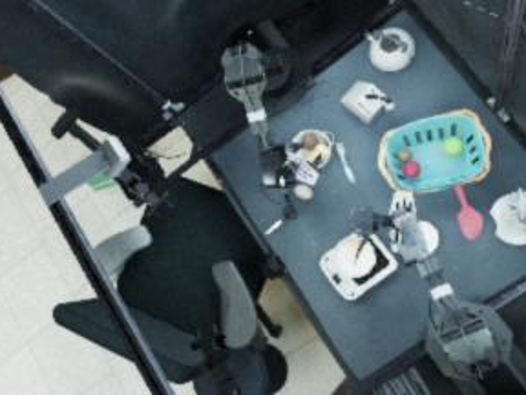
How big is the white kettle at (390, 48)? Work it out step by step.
Real span ≈ 12.6 cm
Edges: (369, 54), (414, 43)
Span in pixels = sqrt((414 - 369)^2 + (54 - 43)^2) = 46 px
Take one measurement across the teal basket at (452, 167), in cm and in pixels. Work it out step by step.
Real span ≈ 20.3 cm
Edges: (426, 118), (443, 189)
Span in pixels = sqrt((443 - 426)^2 + (189 - 118)^2) = 73 px
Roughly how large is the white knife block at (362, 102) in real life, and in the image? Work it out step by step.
Real span ≈ 10.7 cm
Edges: (352, 113), (377, 87)
Span in pixels = sqrt((377 - 352)^2 + (113 - 87)^2) = 36 px
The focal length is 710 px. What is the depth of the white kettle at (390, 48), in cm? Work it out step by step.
Distance from the camera = focal length * real span / span in pixels = 710 * 12.6 / 46 = 194.5 cm
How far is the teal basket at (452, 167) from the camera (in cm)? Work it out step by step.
Distance from the camera = focal length * real span / span in pixels = 710 * 20.3 / 73 = 197.4 cm
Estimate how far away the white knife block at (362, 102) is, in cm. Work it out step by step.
Distance from the camera = focal length * real span / span in pixels = 710 * 10.7 / 36 = 211.0 cm
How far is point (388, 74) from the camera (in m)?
2.08
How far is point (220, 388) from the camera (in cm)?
183.0
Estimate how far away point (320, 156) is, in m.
2.01
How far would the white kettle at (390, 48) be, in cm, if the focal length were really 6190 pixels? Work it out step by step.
Distance from the camera = focal length * real span / span in pixels = 6190 * 12.6 / 46 = 1695.5 cm
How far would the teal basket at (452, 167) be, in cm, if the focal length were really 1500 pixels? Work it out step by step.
Distance from the camera = focal length * real span / span in pixels = 1500 * 20.3 / 73 = 417.1 cm
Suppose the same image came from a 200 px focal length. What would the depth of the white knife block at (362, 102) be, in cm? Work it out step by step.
Distance from the camera = focal length * real span / span in pixels = 200 * 10.7 / 36 = 59.4 cm
